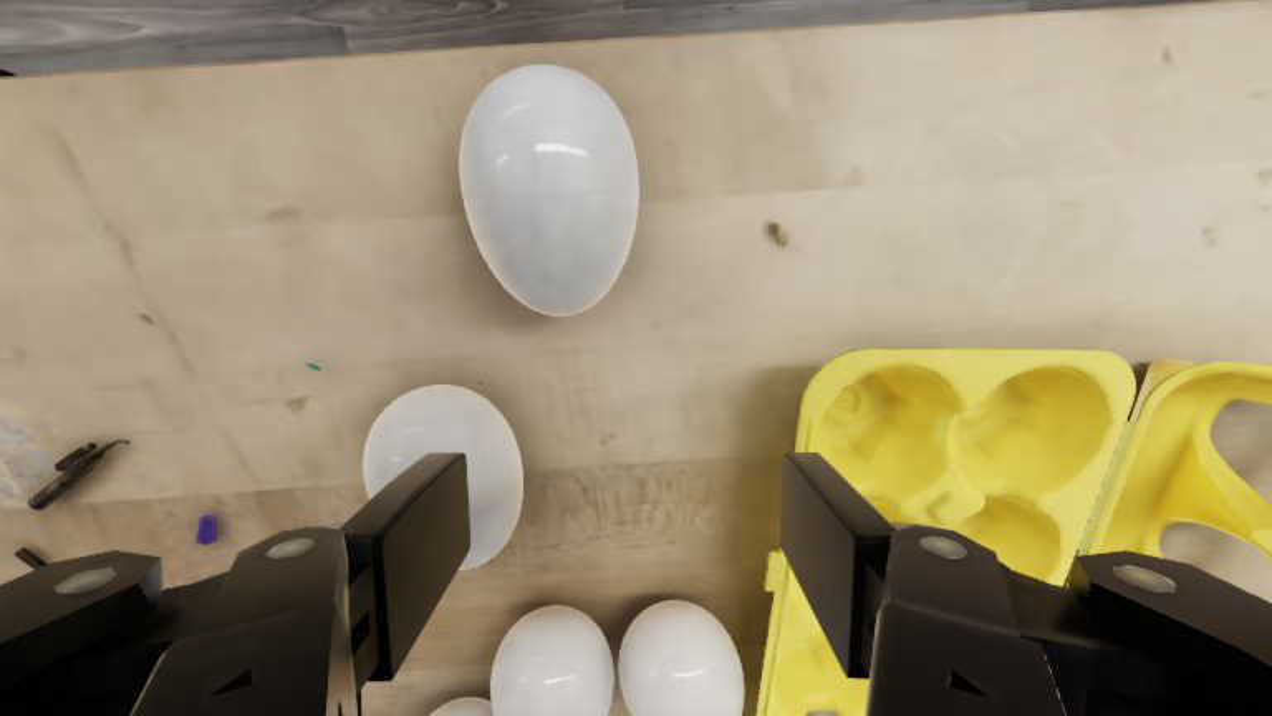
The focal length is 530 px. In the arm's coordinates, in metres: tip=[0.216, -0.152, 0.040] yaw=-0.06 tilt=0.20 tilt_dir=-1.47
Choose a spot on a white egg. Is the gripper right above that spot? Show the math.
White egg: at (515, 191)
Where the gripper would land: (622, 369)
Offset right in the image ~ -0.024 m
Offset up in the image ~ 0.061 m
Image right, in the arm's axes = (cos(yaw), sin(yaw)) = (cos(-0.06), sin(-0.06)) = (0.998, -0.060)
Image up, in the arm's axes = (-sin(yaw), cos(yaw)) = (0.060, 0.998)
Move = offset right * image right + offset up * image up = -0.024 * (0.998, -0.060) + 0.061 * (0.060, 0.998) = (-0.020, 0.062) m
Goal = tip + move = (0.216, -0.152) + (-0.020, 0.062) = (0.196, -0.090) m
Distance to move = sqrt((-0.020)**2 + 0.062**2) = 0.065 m
Lined up (within 0.02 m)? 0.065 >= 0.02, so no
